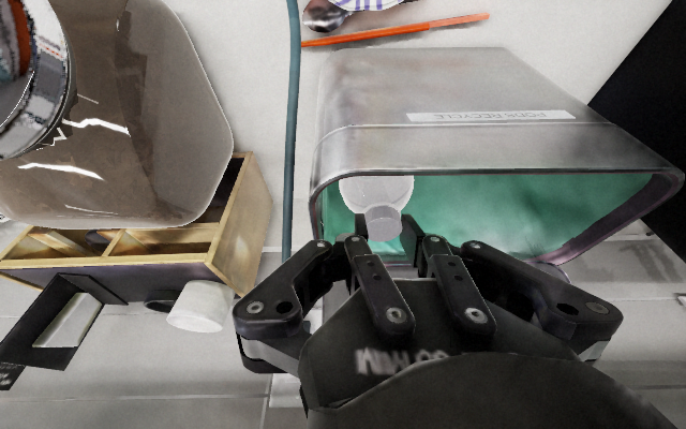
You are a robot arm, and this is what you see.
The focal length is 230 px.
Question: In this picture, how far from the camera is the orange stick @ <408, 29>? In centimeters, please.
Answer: 23.9 centimeters

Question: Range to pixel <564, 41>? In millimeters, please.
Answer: 262 millimeters

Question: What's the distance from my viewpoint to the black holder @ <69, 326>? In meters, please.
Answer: 0.272 meters

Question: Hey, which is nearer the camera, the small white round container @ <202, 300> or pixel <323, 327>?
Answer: Pixel <323, 327>

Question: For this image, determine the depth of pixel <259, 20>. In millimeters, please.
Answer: 244 millimeters

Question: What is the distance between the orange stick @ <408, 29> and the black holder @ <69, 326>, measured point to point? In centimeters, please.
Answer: 50.8 centimeters

